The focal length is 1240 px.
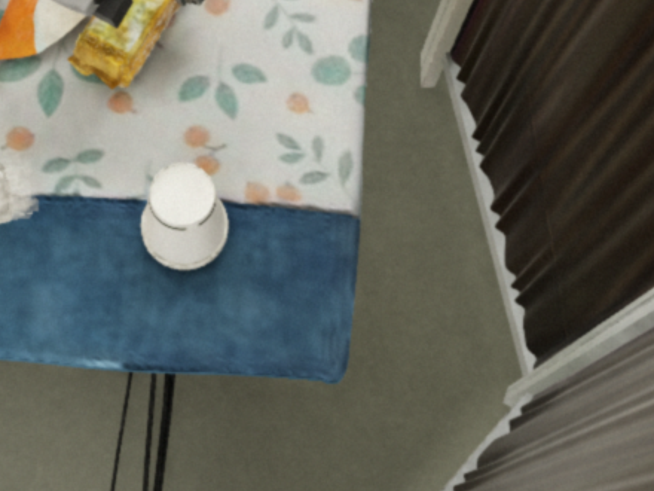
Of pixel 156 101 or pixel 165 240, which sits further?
pixel 156 101

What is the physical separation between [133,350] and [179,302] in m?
0.06

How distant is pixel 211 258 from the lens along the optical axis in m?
1.07

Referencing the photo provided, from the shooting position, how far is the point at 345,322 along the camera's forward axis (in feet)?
3.52

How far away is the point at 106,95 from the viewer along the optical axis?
1113 millimetres

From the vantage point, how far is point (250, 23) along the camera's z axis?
1.14m

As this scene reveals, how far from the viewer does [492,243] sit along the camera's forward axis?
1738 millimetres

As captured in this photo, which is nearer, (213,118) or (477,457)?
(213,118)

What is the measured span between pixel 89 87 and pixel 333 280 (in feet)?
0.93

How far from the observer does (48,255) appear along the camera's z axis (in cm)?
106.7

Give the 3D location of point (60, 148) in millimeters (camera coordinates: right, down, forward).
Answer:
(-239, -87, 1092)

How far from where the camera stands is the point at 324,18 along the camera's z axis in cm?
114.9

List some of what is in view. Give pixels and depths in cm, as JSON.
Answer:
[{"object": "white cup", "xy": [176, 228], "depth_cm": 99.1}]

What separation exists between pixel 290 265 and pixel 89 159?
20.3 centimetres

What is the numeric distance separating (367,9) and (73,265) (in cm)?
36.3

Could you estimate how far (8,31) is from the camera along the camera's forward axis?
43.12 inches

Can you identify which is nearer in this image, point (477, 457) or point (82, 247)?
point (82, 247)

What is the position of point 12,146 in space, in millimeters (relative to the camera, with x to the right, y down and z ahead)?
(-282, -88, 1091)
